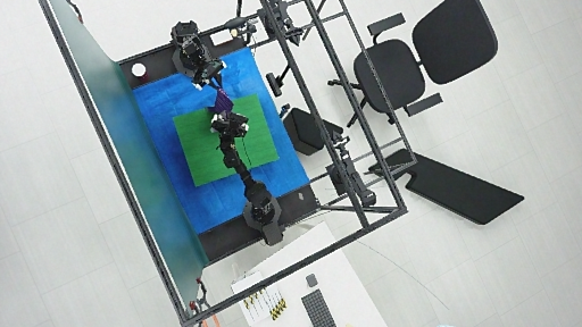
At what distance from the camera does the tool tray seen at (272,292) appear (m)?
2.12 metres
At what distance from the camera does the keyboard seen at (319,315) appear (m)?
2.17 metres
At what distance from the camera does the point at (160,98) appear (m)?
2.13 metres
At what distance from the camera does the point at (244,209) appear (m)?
2.12 metres
